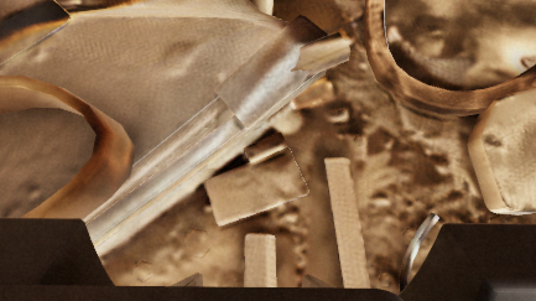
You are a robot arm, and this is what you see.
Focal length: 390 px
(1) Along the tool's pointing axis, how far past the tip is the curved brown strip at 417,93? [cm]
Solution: 9.4
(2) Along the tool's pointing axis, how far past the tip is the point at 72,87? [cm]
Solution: 4.3
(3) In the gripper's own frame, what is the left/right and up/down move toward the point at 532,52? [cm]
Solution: right 17.3 and up 5.6
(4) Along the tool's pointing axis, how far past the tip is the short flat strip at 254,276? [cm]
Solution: 2.8
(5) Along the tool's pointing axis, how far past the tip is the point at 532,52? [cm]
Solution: 12.3
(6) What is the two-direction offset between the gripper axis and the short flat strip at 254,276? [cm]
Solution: right 0.1 and down 2.9
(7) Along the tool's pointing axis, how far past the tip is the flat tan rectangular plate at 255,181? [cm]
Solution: 6.3
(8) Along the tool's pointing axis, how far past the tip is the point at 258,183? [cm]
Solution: 6.2
